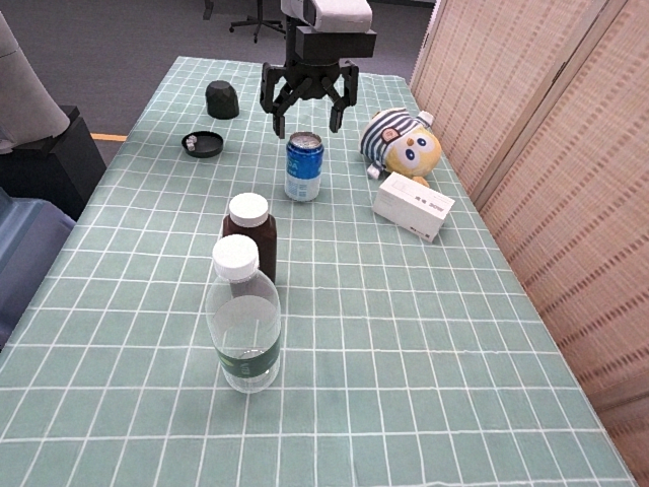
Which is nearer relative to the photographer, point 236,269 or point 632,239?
point 236,269

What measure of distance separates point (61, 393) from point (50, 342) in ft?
0.225

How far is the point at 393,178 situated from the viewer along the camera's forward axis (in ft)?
1.887

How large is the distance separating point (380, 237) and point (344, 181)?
0.164 meters

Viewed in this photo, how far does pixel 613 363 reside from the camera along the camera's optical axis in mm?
547

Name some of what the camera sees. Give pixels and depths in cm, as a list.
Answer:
- yellow plush toy (417, 152): 60.7 cm
- white box (426, 213): 52.8 cm
- black dice cup (217, 91): 71.0 cm
- clear water bottle (238, 339): 25.0 cm
- black round dice tray (214, 143): 67.3 cm

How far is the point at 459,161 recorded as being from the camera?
86.4cm

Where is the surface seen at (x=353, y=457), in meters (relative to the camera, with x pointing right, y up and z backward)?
(0.031, -0.226, -0.333)

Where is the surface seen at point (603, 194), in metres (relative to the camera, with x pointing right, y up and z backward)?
(0.473, 0.083, -0.533)

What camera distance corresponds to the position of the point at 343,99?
492mm

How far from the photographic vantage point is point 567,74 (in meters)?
0.567

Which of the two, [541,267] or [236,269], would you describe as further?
[541,267]

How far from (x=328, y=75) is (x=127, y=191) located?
15.44 inches

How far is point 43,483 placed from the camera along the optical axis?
0.957 ft

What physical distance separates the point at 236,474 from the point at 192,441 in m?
0.057

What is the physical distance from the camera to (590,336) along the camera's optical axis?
1.896 ft

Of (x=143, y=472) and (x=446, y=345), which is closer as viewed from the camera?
(x=143, y=472)

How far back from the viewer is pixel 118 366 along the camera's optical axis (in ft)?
1.190
